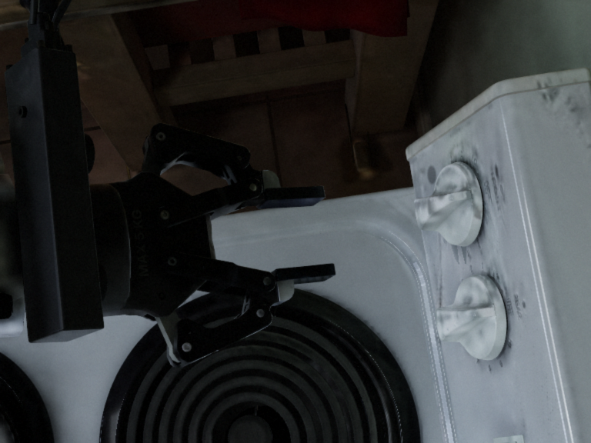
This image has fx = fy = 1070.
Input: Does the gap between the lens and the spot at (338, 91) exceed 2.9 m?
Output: No
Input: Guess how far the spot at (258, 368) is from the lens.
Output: Roughly 0.825 m
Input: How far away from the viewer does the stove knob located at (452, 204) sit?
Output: Roughly 0.648 m
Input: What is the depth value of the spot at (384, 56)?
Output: Roughly 1.407 m
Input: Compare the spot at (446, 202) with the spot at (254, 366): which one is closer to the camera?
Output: The spot at (446, 202)
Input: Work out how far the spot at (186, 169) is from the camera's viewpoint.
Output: Roughly 1.785 m
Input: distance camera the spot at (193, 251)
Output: Roughly 0.602 m
